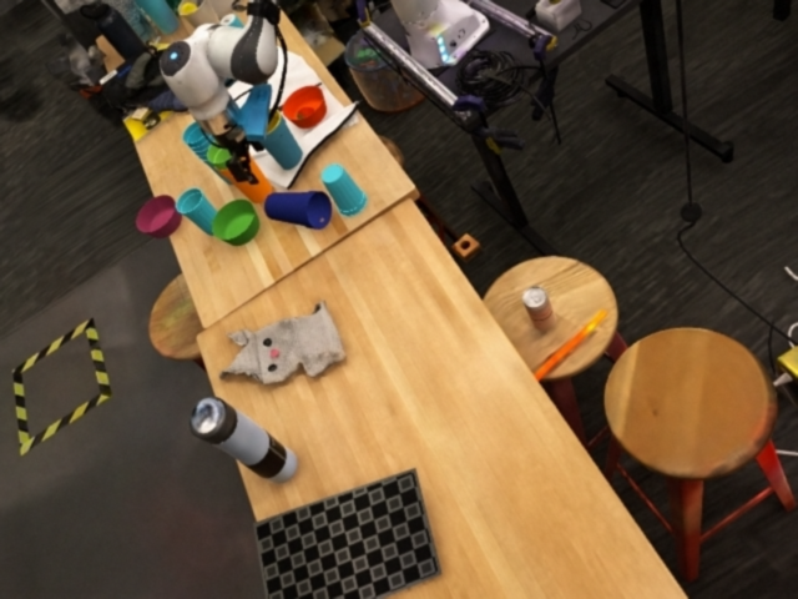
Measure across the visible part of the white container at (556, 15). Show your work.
Actual span ≈ 13.1 cm
Endpoints: (525, 15), (578, 15)
Span in the image = 578 - 525 = 53 px
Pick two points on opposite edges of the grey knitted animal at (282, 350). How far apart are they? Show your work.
Actual span ≈ 28.1 cm
Endpoints: (219, 373), (337, 331)
Span in the image = √((337 - 219)² + (373 - 331)²) = 125 px
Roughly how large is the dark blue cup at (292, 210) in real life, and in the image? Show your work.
Actual span ≈ 16.2 cm
Endpoints: (264, 210), (331, 210)
Span in the image = 331 - 264 = 67 px
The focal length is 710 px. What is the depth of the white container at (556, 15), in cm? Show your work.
Depth = focal length × actual span / span in the image = 710 × 13.1 / 53 = 175.5 cm
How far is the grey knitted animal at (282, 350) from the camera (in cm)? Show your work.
Depth = focal length × actual span / span in the image = 710 × 28.1 / 125 = 159.6 cm
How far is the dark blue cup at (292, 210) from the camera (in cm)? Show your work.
Depth = focal length × actual span / span in the image = 710 × 16.2 / 67 = 171.7 cm
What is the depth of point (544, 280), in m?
1.750
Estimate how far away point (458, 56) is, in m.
1.859
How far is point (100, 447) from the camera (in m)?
2.945
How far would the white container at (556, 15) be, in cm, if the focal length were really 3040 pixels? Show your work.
Depth = focal length × actual span / span in the image = 3040 × 13.1 / 53 = 751.4 cm
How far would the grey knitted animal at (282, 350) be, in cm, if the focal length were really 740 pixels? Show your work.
Depth = focal length × actual span / span in the image = 740 × 28.1 / 125 = 166.4 cm
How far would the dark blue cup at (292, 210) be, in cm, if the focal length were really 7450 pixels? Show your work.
Depth = focal length × actual span / span in the image = 7450 × 16.2 / 67 = 1801.3 cm
